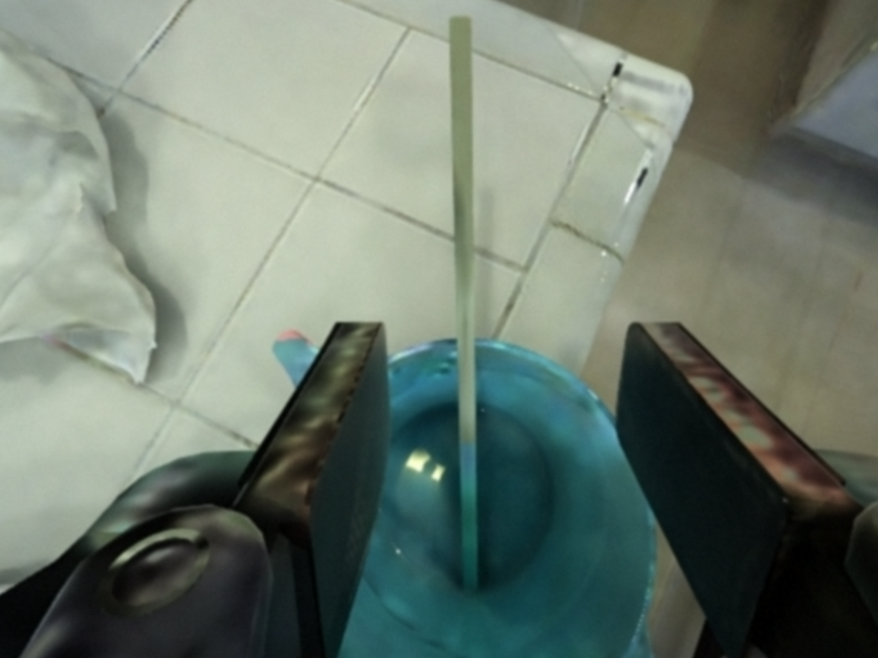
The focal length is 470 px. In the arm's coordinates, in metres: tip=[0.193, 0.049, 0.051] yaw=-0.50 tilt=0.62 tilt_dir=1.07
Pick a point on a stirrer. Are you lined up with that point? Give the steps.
Stirrer: at (465, 218)
Going straight down, the gripper lands at: (482, 396)
Offset right in the picture: about -0.006 m
Offset up in the picture: about 0.040 m
Picture right, in the arm's axes = (cos(yaw), sin(yaw)) = (cos(-0.50), sin(-0.50)) = (0.878, -0.479)
Picture up, in the arm's axes = (-sin(yaw), cos(yaw)) = (0.479, 0.878)
Move = offset right * picture right + offset up * picture up = -0.006 * (0.878, -0.479) + 0.040 * (0.479, 0.878) = (0.014, 0.038) m
Goal = tip + move = (0.193, 0.049) + (0.014, 0.038) = (0.207, 0.087) m
Length of the move = sqrt(0.014^2 + 0.038^2) = 0.040 m
Lined up (within 0.02 m)? 0.040 >= 0.02, so no
